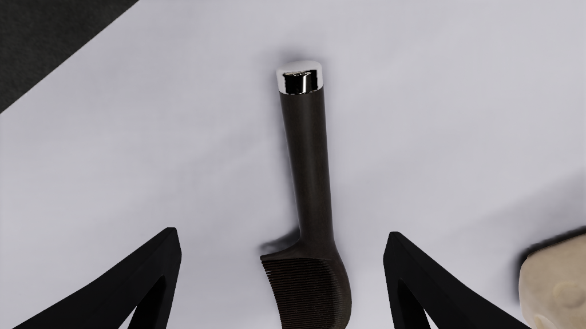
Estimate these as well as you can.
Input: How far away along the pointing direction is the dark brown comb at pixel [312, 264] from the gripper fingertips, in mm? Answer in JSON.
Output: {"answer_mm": 56}
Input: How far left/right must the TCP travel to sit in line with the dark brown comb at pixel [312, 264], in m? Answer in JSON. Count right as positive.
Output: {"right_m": 0.016}
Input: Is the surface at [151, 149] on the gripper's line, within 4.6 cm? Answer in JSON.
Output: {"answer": false}
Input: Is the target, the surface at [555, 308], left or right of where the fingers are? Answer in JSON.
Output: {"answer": "right"}
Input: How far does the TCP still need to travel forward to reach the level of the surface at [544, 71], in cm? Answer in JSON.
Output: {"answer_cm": 7.9}
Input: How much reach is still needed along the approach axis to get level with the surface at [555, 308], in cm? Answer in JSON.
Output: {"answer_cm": 3.6}
